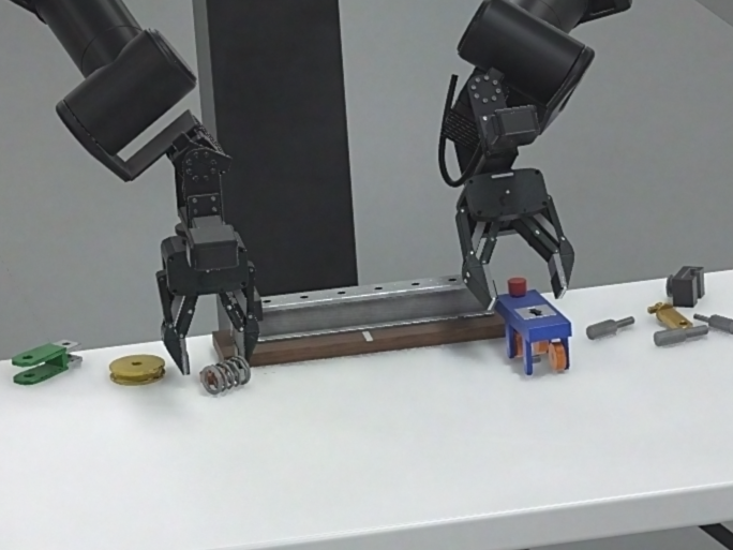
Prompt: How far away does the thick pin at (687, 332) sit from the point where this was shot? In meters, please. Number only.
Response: 4.25

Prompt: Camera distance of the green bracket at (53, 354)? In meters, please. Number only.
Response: 4.27

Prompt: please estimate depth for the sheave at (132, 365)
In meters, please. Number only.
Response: 4.25

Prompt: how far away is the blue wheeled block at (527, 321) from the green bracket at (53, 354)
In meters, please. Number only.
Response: 0.48

